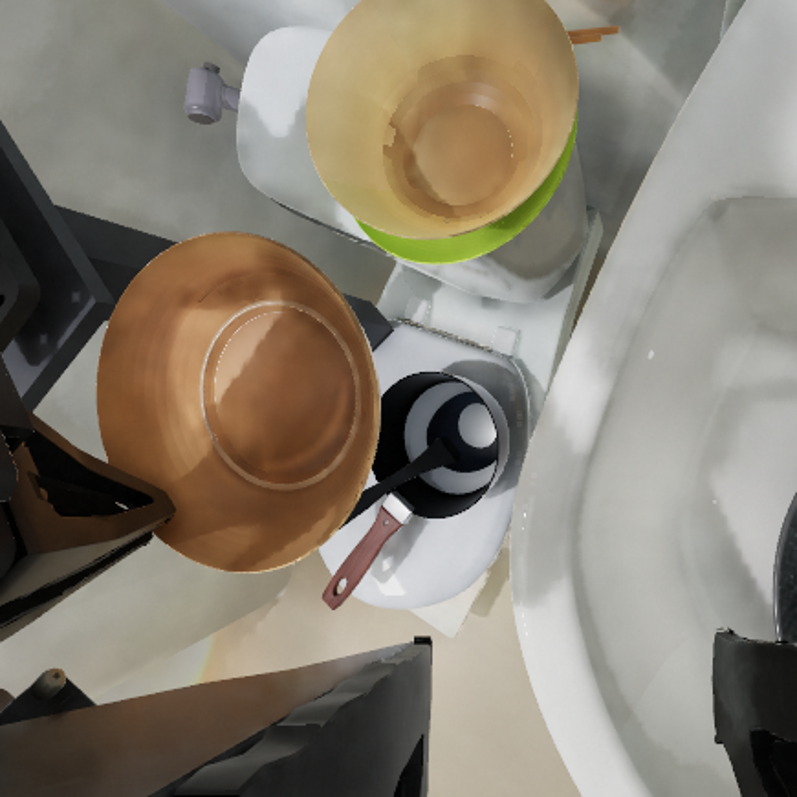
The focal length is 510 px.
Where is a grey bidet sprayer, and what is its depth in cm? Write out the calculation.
Location: (209, 105)
Edges: (208, 124), (217, 67)
Apparent size = √((217 − 208)² + (124 − 67)²) = 58 px
Real size ≈ 7.0 cm
Distance = focal length × real size ÷ apparent size = 510 × 7.0 ÷ 58 = 61.6 cm
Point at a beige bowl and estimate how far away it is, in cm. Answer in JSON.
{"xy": [453, 83], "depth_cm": 38.0}
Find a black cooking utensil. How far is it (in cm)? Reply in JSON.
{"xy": [440, 455], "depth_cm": 68.4}
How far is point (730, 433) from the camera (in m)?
0.29
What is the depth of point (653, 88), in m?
0.40
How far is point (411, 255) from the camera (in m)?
0.39
